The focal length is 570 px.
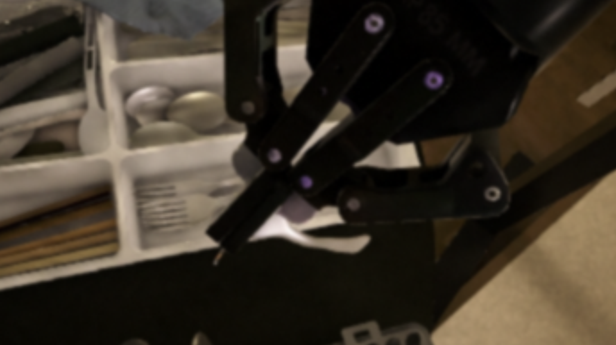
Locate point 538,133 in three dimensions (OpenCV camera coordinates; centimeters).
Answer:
(63.3, -10.8, 151.7)

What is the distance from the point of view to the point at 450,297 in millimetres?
1301

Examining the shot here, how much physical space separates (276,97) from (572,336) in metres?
1.353

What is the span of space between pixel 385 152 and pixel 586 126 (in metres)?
1.186

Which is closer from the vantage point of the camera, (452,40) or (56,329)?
(452,40)

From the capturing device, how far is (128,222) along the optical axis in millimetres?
503

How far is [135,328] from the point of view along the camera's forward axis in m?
0.511

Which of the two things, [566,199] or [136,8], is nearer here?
[136,8]

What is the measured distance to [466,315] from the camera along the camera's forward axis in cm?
130.2

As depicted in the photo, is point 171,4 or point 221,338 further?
point 171,4

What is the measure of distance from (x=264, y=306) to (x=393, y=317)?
0.407 ft

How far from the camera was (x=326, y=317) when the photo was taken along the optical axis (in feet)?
1.765

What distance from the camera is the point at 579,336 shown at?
1.323 metres

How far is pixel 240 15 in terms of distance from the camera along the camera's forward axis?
7.25 inches

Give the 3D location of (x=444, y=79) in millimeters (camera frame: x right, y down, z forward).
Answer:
(43, -29, 173)

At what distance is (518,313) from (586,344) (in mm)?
180

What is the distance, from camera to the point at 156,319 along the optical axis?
0.516m
